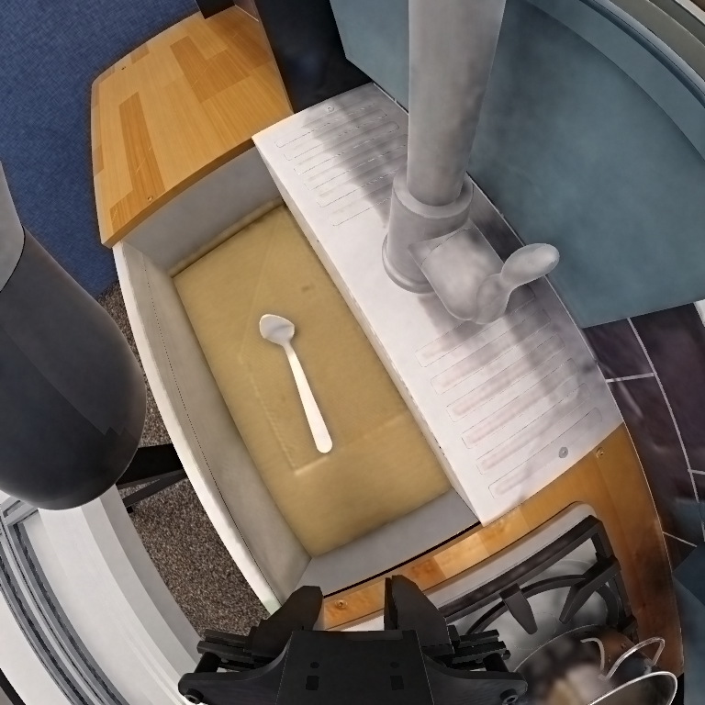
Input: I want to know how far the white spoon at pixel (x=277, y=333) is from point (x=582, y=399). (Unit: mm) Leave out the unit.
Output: 247
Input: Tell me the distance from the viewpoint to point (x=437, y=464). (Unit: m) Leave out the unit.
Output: 0.276
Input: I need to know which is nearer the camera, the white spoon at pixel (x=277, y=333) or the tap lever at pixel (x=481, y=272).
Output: tap lever
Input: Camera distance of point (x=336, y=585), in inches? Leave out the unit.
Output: 7.7
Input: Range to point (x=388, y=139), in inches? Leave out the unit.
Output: 8.6
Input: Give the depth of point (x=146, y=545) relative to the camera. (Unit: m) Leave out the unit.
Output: 0.715
